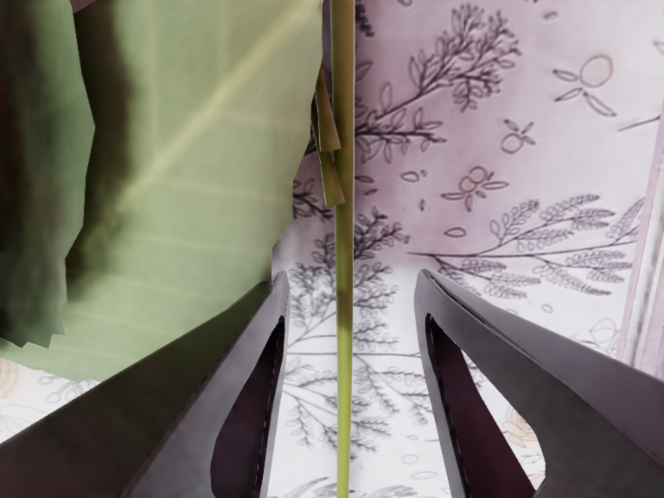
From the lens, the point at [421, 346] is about 98 millimetres away.
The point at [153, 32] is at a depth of 65 millimetres.
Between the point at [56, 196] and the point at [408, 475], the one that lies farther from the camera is the point at [408, 475].
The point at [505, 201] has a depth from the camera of 108 millimetres.
